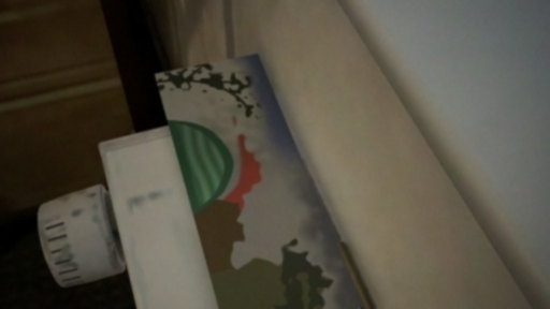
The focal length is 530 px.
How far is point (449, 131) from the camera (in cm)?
15.7
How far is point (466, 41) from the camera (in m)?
0.177
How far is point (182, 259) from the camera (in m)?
0.305
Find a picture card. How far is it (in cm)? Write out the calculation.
Location: (213, 119)
Edges: (191, 209), (309, 176)
Size in the image = √((309 − 191)² + (209 − 176)²) = 123 px
Real size ≈ 7.7 cm
Distance from the camera = focal length × real size / size in the image = 530 × 7.7 / 123 = 33.2 cm
